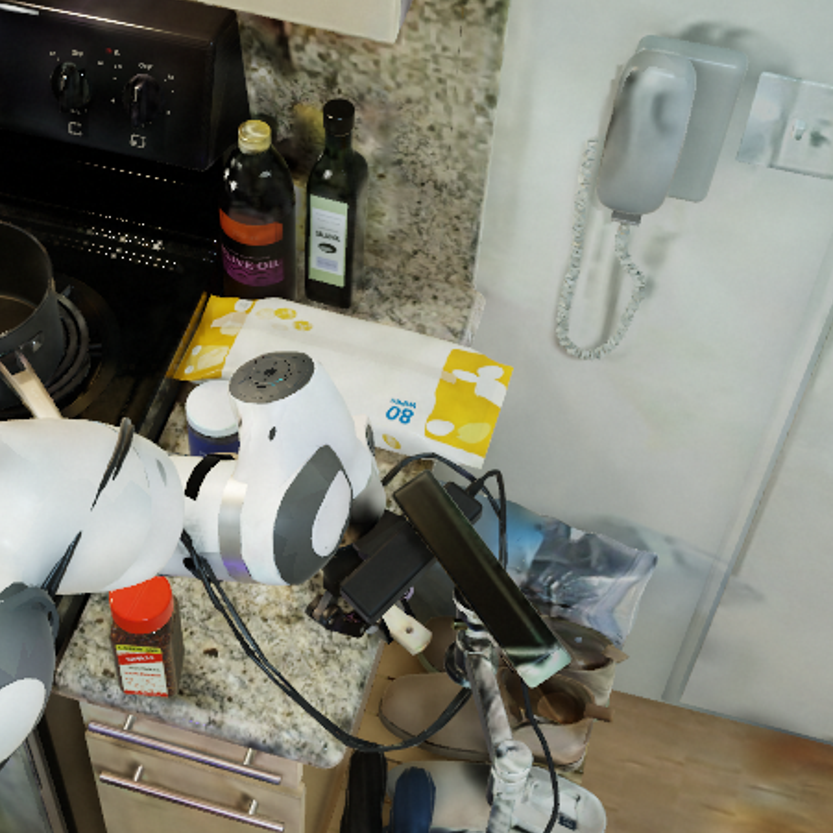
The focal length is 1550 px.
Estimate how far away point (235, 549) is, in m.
1.170
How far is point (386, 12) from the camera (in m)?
1.134
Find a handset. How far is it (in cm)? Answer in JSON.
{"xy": [652, 157], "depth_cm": 148.7}
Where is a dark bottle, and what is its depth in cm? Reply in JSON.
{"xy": [325, 255], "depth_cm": 170.2}
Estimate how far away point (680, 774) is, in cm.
233.1
